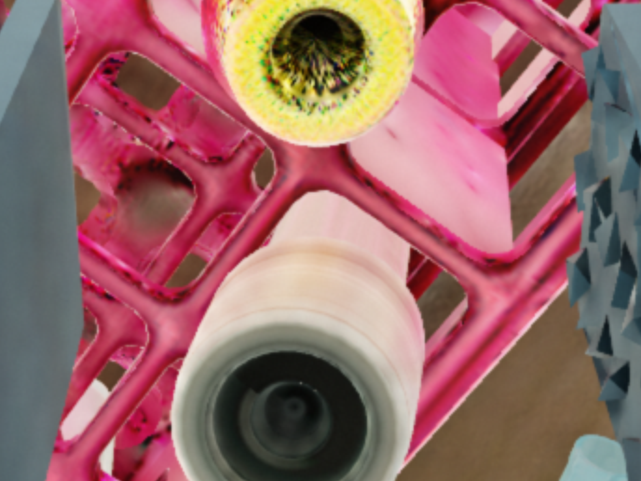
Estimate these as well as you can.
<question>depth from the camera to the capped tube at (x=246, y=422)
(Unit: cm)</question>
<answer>10.8 cm</answer>
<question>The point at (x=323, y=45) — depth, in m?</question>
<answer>0.123 m</answer>
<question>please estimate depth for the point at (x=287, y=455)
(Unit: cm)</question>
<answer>10.9 cm</answer>
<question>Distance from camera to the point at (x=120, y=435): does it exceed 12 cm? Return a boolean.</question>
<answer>True</answer>
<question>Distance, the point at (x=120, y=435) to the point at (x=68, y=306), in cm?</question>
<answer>14.2 cm</answer>
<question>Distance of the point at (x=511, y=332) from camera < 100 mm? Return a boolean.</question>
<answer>False</answer>
